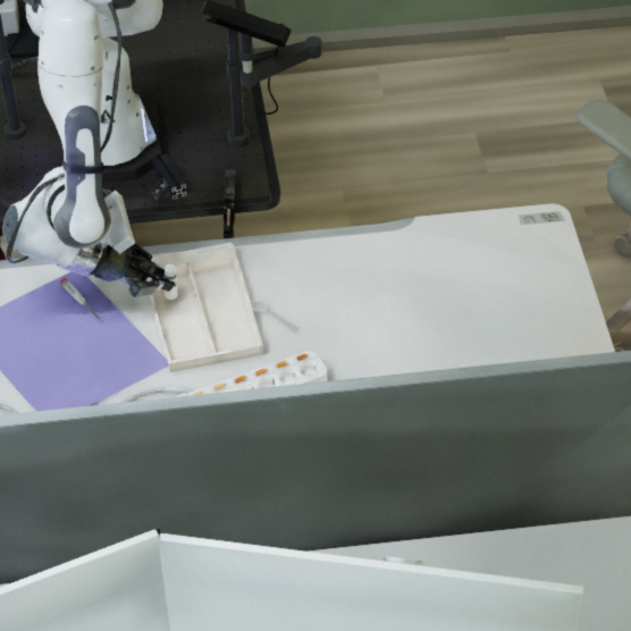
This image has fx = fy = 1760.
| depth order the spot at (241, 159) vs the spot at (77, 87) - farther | spot at (241, 159) |
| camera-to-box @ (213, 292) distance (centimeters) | 338 |
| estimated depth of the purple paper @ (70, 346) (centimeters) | 329 |
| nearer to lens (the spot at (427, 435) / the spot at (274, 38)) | spot at (427, 435) |
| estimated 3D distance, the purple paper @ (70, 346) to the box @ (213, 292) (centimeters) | 30 |
